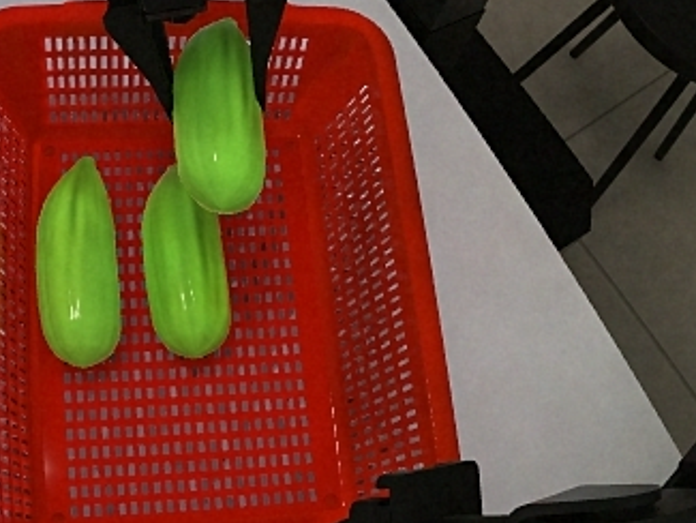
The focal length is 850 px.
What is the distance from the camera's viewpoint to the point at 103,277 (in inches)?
19.34

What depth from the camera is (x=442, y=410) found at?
44.8 centimetres

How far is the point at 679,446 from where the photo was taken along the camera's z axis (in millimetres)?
1410

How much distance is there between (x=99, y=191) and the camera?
51.5 centimetres

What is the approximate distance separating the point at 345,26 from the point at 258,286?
6.98 inches

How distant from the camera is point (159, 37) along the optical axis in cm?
44.4

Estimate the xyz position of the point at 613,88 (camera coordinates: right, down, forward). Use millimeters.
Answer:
(546, -356, 1667)

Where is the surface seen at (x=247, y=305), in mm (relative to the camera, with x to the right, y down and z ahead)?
(-65, 28, 549)

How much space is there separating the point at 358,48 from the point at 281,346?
0.648 feet

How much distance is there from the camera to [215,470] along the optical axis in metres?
0.505

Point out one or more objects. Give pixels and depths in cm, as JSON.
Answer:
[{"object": "green elongated vegetable", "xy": [88, 335], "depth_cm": 47.4}, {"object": "stool", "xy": [694, 3], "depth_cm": 116.4}, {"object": "red plastic basket", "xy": [333, 65], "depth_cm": 55.1}]

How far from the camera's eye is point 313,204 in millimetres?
584

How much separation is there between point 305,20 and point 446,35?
0.394 metres

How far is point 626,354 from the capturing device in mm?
1450
